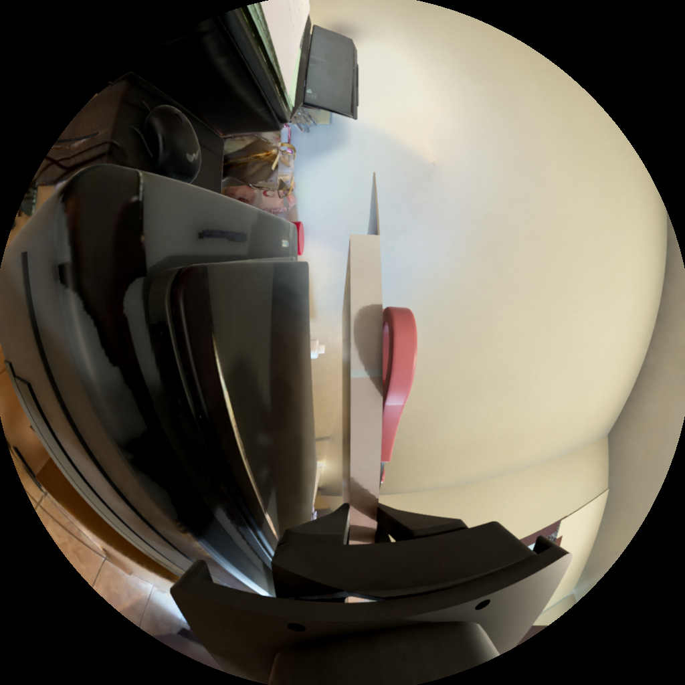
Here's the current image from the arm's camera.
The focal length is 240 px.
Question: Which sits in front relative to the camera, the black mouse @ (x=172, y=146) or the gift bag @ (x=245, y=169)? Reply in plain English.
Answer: Between the black mouse @ (x=172, y=146) and the gift bag @ (x=245, y=169), the one more in the foreground is the black mouse.

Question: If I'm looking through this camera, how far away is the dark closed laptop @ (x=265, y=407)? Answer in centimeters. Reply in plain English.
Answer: Seen from the camera, the dark closed laptop @ (x=265, y=407) lies at a depth of 12.8cm.

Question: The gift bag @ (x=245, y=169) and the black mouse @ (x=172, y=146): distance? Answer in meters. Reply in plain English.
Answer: The Euclidean distance from the gift bag @ (x=245, y=169) to the black mouse @ (x=172, y=146) measures 0.148m.

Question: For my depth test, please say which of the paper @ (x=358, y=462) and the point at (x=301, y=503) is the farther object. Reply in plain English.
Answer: For the paper @ (x=358, y=462) versus the point at (x=301, y=503), the deeper object is the point at (x=301, y=503).

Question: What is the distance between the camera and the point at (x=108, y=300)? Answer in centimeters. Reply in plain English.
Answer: The camera is separated from the point at (x=108, y=300) by 4.7cm.

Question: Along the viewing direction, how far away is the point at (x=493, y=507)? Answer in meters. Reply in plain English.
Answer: In camera coordinates, the point at (x=493, y=507) has a depth of 0.743m.

